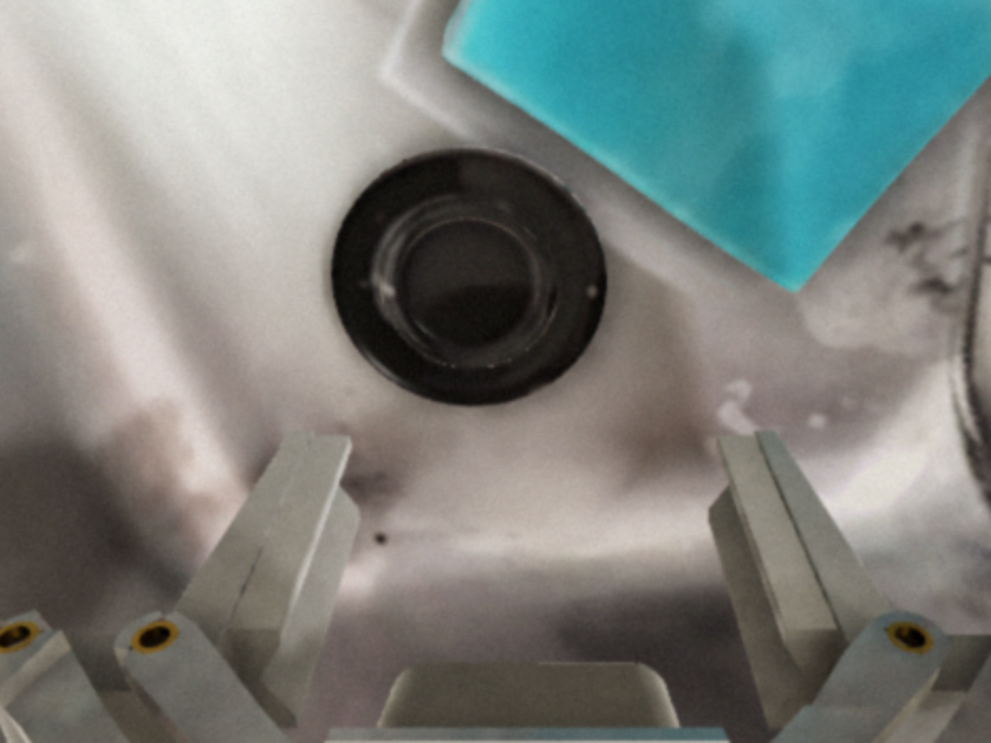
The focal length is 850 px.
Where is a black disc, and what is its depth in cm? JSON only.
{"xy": [514, 298], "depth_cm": 25.5}
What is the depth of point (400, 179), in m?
0.235
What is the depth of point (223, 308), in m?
0.252
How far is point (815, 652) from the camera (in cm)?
12.8
